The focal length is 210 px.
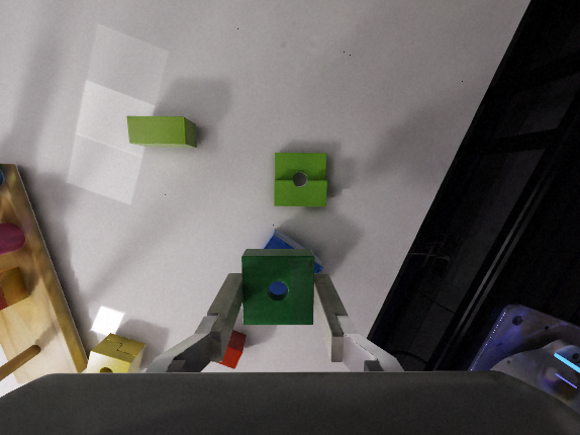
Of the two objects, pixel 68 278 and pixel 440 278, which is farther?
pixel 440 278

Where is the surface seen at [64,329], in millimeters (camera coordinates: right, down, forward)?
(-289, 141, 259)

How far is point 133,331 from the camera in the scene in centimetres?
28.3

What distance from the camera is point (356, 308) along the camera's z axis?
290 millimetres

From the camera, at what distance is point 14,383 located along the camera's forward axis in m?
0.293

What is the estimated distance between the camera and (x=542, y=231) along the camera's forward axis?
11.23 inches

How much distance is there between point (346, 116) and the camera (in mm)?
239

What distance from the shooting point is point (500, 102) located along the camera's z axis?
110.5cm

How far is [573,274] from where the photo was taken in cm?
30.1

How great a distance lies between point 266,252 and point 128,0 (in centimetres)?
30.3

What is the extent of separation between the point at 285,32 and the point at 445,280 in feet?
4.333

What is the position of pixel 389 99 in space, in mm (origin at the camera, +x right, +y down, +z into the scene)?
(112, -135, 238)

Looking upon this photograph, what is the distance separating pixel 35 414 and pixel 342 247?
25.4cm

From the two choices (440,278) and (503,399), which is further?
(440,278)

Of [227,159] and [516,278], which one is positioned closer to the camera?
[227,159]

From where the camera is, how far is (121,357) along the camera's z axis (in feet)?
0.851

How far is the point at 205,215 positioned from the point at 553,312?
1.595ft
